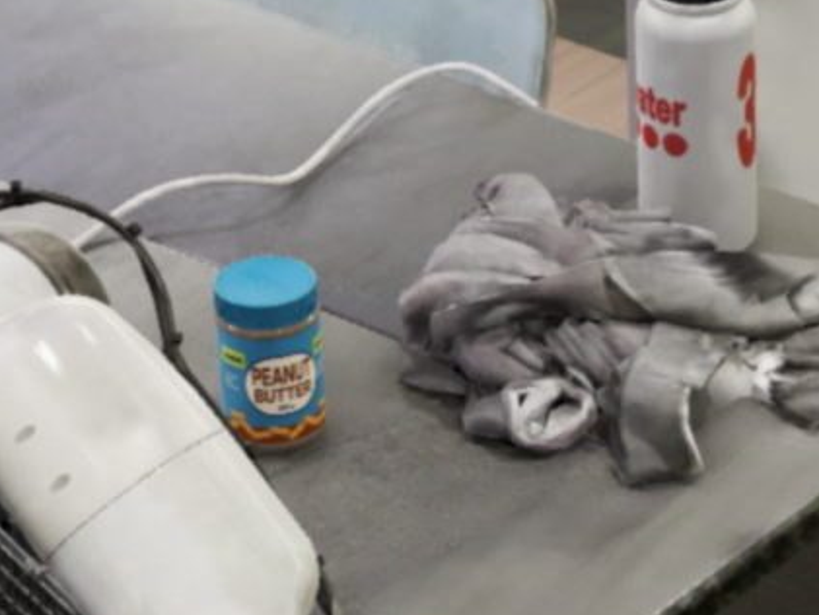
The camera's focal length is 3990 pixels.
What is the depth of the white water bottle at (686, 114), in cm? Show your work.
True size: about 9.1 cm
Opposite edges: (636, 114), (756, 114)
Size in the image = 756 - 636 = 120 px
Distance = focal length * true size / size in the image = 3990 * 9.1 / 120 = 302.6 cm
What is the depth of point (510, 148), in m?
3.237
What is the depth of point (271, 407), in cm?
279.9
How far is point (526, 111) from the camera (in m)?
3.293
